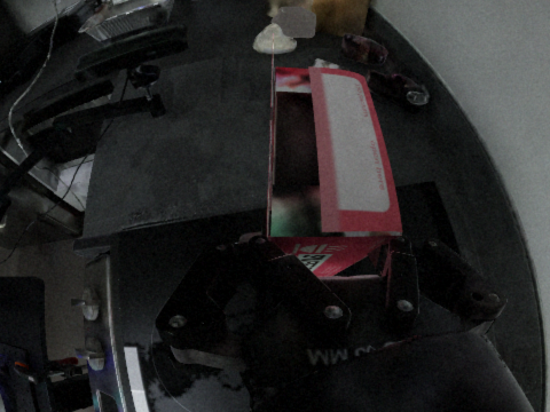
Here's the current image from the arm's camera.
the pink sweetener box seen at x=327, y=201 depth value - 4.7 in.
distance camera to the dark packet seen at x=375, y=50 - 17.6 in.
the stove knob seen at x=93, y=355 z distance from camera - 9.5 in.
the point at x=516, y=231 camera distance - 9.4 in.
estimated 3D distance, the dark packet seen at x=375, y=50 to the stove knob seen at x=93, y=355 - 29.3 in.
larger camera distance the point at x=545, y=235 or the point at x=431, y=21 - The point at x=431, y=21.
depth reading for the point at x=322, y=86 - 5.9 in.
